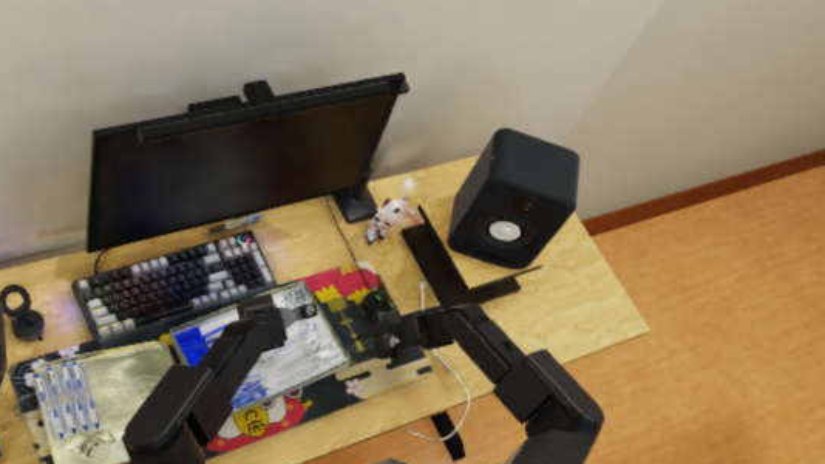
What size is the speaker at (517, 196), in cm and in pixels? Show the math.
Real span ≈ 28.1 cm
Opposite edges: (494, 264), (538, 137)
Span in pixels = √((538 − 494)² + (264 − 137)²) = 134 px
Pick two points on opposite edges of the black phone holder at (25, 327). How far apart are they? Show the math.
Real span ≈ 11.2 cm
Opposite edges: (9, 284), (34, 340)
Span in pixels = √((34 − 9)² + (340 − 284)²) = 61 px
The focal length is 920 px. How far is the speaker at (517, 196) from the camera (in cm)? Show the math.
Depth = focal length × real span / span in pixels = 920 × 28.1 / 134 = 192.9 cm
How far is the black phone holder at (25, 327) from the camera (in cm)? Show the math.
Depth = focal length × real span / span in pixels = 920 × 11.2 / 61 = 168.9 cm
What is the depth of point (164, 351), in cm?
177.9
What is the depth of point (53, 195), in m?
1.72
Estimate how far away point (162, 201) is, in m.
1.61
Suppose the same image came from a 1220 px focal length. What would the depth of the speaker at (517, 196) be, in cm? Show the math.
Depth = focal length × real span / span in pixels = 1220 × 28.1 / 134 = 255.8 cm
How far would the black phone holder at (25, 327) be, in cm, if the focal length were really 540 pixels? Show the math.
Depth = focal length × real span / span in pixels = 540 × 11.2 / 61 = 99.1 cm
